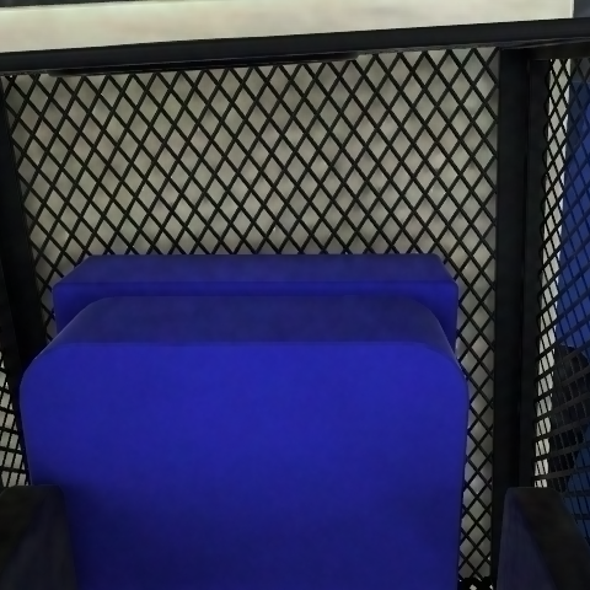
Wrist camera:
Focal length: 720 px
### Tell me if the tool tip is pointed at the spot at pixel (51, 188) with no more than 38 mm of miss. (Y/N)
N

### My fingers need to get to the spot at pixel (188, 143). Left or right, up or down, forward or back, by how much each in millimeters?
Left by 17 mm, up by 51 mm, forward by 36 mm

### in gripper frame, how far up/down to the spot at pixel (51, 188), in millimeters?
Up by 43 mm

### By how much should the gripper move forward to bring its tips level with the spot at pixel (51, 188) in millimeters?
36 mm

